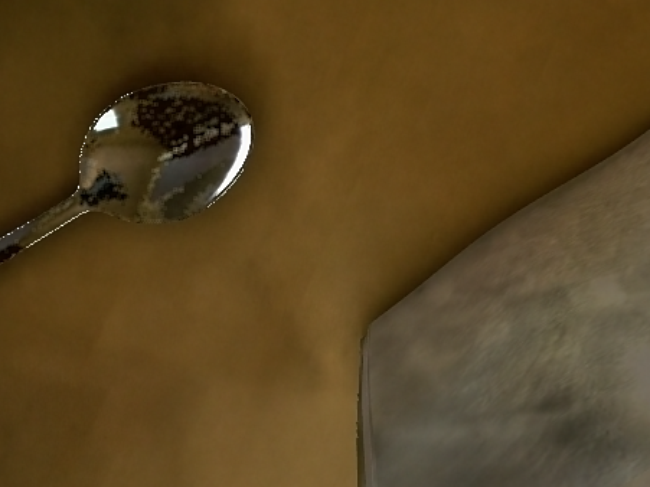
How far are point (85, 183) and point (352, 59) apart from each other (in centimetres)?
9.2

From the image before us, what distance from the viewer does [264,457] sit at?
13.35 inches

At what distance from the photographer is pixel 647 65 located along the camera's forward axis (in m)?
0.28

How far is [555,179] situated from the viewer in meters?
0.30

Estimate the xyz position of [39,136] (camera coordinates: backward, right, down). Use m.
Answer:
(-0.304, -0.089, -0.034)

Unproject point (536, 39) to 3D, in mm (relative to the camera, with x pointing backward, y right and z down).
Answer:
(-282, 64, -62)

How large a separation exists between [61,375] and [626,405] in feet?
0.70

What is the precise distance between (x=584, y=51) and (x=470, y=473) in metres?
0.14

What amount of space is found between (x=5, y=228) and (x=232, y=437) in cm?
10.4

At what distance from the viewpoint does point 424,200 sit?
0.30m

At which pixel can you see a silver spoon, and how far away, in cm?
(140, 173), 30.3 cm

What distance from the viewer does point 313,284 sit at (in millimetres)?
315

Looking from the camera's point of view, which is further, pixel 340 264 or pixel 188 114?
pixel 340 264

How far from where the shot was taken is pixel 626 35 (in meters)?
0.28

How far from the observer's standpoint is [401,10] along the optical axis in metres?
0.28

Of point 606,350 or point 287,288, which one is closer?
point 606,350

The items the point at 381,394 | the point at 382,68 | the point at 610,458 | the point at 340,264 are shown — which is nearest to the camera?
the point at 610,458

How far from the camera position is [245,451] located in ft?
1.11
